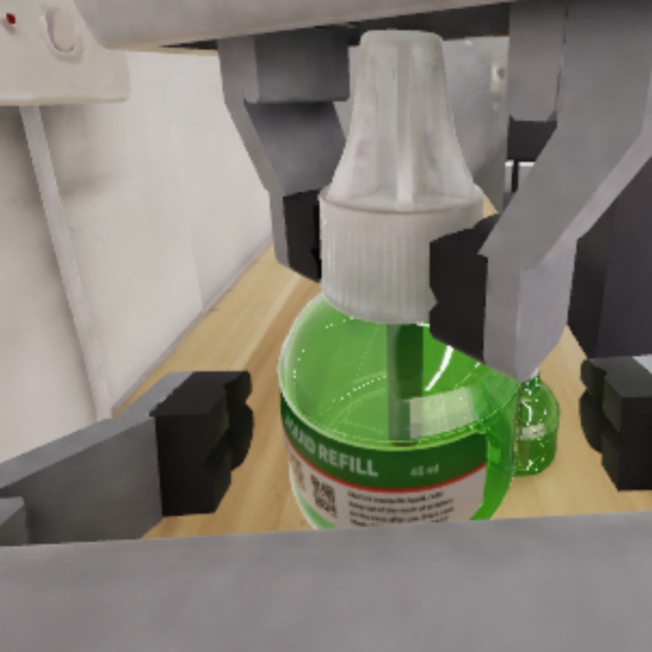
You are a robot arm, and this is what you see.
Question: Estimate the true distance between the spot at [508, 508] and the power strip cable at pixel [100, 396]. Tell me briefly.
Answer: Approximately 22.7 centimetres.

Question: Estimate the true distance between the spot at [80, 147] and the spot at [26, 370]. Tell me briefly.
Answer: Approximately 11.5 centimetres.

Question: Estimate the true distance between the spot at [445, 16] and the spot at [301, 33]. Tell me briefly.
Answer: Approximately 2.8 centimetres.

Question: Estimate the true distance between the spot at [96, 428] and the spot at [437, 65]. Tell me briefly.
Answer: Approximately 7.5 centimetres.

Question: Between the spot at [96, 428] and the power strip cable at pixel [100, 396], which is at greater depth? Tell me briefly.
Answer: The power strip cable at pixel [100, 396] is the farther one.

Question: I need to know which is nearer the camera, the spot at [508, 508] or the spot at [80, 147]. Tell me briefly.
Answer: It's the spot at [508, 508].

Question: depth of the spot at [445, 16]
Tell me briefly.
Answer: Close to 5.5 centimetres.

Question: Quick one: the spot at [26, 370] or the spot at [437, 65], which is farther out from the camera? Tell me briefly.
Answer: The spot at [26, 370] is the farther one.

